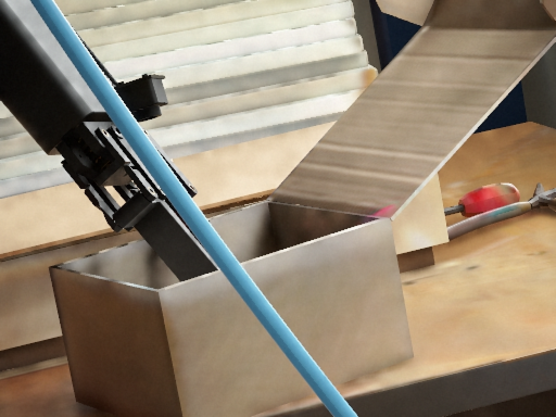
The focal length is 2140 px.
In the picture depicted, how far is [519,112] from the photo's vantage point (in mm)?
2321

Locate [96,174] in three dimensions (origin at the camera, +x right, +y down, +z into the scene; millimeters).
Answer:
(-111, -21, 1301)

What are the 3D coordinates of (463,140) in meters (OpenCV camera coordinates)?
(0.112, -0.041, 1.293)

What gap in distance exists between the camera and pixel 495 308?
4.482ft

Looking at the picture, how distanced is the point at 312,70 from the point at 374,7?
66.9 cm

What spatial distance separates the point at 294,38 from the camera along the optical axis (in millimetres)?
1661

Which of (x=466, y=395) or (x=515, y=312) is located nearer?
(x=466, y=395)

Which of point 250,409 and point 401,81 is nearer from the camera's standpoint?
point 250,409

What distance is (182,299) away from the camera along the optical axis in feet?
3.936

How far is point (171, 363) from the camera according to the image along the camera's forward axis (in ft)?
3.939

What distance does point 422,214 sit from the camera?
1.488 metres

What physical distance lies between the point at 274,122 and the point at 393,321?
404mm

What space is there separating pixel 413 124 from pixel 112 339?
9.50 inches

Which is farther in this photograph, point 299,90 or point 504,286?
point 299,90

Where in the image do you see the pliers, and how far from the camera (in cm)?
(497,214), 159.4 cm

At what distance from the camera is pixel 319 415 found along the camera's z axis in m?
1.230

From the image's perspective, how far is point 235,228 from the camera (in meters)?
1.371

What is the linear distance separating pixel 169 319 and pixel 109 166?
0.469 feet
